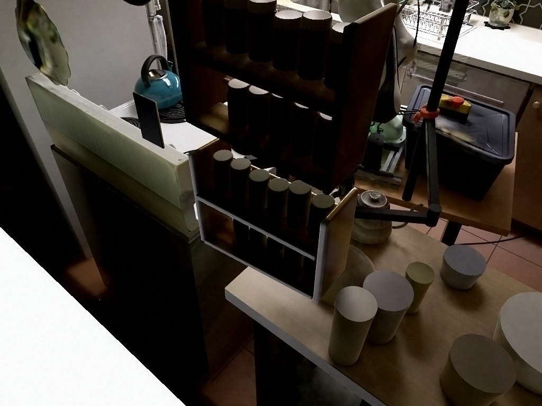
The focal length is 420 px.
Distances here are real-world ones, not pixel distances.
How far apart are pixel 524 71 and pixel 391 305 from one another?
1.663m

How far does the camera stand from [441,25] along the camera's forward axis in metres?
2.179

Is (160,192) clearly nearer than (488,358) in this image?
No

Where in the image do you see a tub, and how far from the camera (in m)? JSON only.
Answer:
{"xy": [468, 379], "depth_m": 0.811}

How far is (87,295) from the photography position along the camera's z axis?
2134 mm

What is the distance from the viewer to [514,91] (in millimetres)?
2056

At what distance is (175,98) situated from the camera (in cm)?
171.9

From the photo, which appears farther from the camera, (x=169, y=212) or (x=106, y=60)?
(x=106, y=60)

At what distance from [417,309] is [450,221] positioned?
29.69 inches

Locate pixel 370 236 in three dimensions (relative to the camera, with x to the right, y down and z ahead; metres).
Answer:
(0.277, 0.093, 1.173)

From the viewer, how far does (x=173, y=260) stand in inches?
54.90

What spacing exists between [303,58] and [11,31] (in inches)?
55.98

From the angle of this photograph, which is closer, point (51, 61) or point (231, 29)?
point (231, 29)

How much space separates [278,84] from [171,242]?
84.7 centimetres

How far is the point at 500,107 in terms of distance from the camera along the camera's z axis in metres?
2.134

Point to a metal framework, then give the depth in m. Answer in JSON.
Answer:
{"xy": [427, 10], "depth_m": 2.527}

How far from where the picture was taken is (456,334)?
1006mm

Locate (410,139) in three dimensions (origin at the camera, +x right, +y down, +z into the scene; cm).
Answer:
(47.1, -21.5, 142.5)

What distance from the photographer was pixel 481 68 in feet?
6.939
